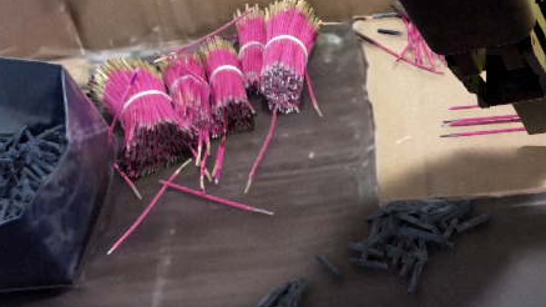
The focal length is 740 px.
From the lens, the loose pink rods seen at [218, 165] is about 0.478 metres away.
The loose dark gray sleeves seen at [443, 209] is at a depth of 0.400 metres.
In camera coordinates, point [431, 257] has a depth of 0.381 metres.
